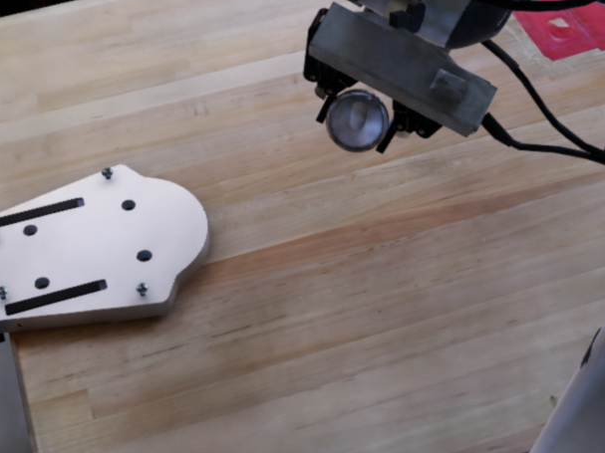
1. need distance the can at (354, 121) to the surface at (526, 197)
Report lengths in mm. Say it as you would aloud.
two hundred ninety-four millimetres
2. How far do you reckon the surface at (46, 413) is from the surface at (274, 23), in mm? Say it as you would aloud.
five hundred sixty-eight millimetres
3. What's the camera's distance to the can at (354, 121), in mm? Say it as you would aloud.
nine hundred fifteen millimetres
4. Estimate the camera's range to the surface at (46, 413). Report lengths in mm. Say it as you would aloud.
nine hundred eighty-one millimetres
5. Hey, which is nearer the camera, the surface at (16, 319) or the surface at (439, 49)?
the surface at (439, 49)
6. How far does the surface at (33, 289) lie from the point of view of this shot, in mm? Say it as you would aloud.
one thousand forty-five millimetres
7. What's the depth to the surface at (274, 23), in mm? Say it as you would aloud.
one thousand three hundred twenty-one millimetres
8. camera to the surface at (526, 197) distance pls
Report lengths in mm. Say it as you would aloud.
one thousand one hundred thirty-four millimetres
